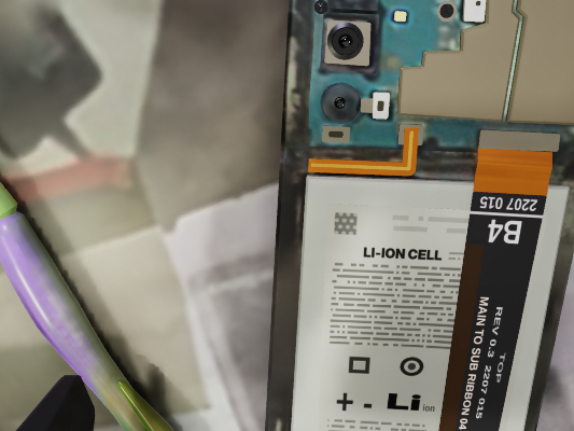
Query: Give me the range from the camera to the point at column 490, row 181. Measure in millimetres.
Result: ~148 mm
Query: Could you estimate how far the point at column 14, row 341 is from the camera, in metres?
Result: ~0.172 m
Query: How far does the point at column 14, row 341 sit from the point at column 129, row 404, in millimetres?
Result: ~36 mm
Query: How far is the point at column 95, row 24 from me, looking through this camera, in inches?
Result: ~5.8 in
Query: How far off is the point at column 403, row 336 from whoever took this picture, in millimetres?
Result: ~161 mm
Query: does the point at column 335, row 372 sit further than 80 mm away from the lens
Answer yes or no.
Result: yes
